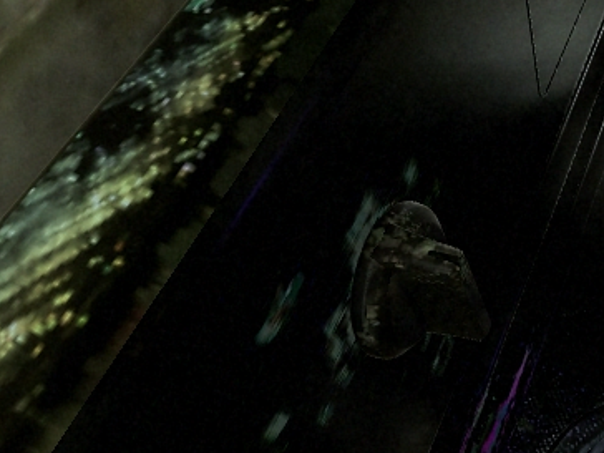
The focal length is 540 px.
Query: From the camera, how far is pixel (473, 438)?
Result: 12.5 inches
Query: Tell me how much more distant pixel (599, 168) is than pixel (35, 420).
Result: 12.2 inches
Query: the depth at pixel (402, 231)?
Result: 5.1 inches
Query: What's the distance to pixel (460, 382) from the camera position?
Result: 12.8 inches
